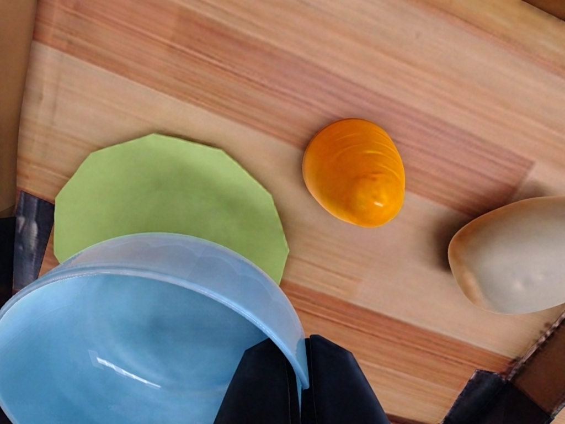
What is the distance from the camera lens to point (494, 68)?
0.12 metres

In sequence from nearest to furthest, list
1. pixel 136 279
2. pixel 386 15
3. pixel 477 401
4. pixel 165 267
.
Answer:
pixel 165 267, pixel 136 279, pixel 386 15, pixel 477 401

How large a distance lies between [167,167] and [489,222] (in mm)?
123

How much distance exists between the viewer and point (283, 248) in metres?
0.14

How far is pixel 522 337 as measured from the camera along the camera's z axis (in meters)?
0.17

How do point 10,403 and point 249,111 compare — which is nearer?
point 10,403

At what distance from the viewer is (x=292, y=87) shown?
0.13 m

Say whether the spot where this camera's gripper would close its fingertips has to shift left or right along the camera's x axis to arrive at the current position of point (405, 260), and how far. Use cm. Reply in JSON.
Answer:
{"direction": "right", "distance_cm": 5.1}

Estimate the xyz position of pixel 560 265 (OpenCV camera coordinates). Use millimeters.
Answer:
(90, 17, 110)

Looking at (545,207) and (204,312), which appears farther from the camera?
(545,207)

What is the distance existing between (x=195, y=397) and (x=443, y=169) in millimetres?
124

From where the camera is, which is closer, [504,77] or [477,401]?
[504,77]

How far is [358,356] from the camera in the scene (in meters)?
0.17

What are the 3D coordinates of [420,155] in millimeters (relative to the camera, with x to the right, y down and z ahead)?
(55, -23, 136)

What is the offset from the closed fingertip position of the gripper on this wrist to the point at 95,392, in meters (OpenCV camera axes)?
(-0.059, 0.015, 0.014)

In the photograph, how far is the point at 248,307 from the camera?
0.211 feet

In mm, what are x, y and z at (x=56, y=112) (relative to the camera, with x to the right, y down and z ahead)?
(-87, -38, 131)

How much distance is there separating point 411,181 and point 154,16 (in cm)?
11.5

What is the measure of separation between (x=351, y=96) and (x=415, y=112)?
2.5cm

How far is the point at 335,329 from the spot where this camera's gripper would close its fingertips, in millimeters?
86

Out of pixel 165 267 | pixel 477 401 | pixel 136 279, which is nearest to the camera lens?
pixel 165 267

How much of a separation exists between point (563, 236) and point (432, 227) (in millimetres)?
45

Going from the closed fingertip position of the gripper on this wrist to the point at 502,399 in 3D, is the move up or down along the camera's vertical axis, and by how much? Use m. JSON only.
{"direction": "down", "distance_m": 0.060}

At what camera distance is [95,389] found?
0.331 ft

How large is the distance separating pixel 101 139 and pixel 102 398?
0.09 metres

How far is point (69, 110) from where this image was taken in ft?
0.43

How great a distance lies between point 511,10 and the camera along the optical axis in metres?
0.12
